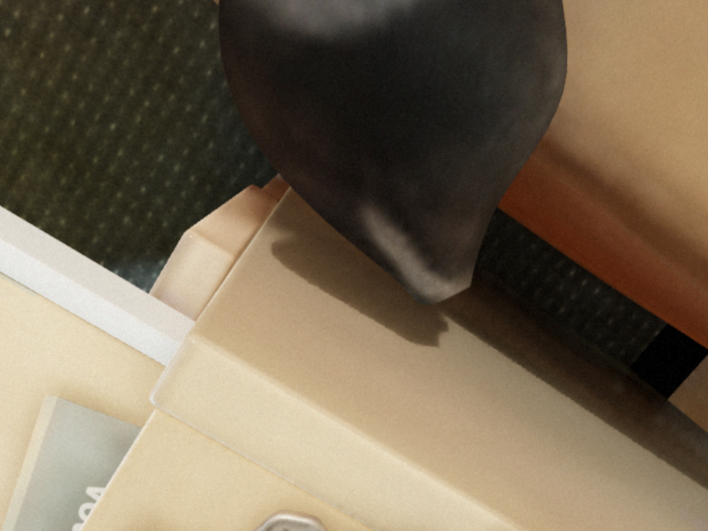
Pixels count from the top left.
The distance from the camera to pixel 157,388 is 4.7 inches.
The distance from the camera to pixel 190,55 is 31.3 inches.
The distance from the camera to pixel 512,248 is 34.5 inches.
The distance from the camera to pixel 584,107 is 6.0 inches.
